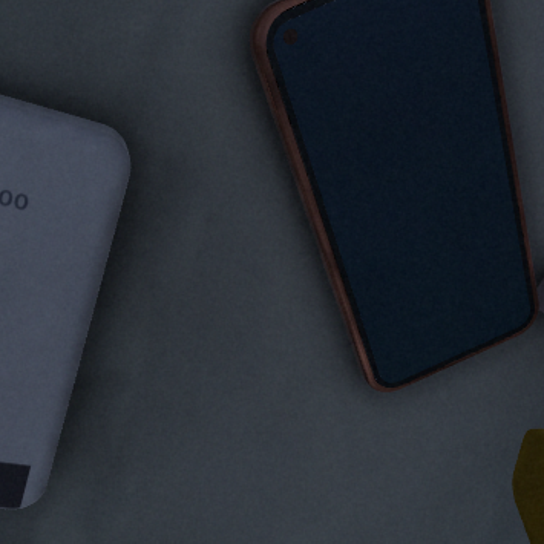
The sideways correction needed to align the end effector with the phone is 7.2 centimetres to the right.
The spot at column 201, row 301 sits 13.6 centimetres from the gripper's fingertips.
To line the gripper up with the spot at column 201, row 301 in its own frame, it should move 0.9 centimetres to the left and 4.6 centimetres down.
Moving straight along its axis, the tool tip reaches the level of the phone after 13.6 centimetres.
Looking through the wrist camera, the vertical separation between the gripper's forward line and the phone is 0.4 centimetres up.
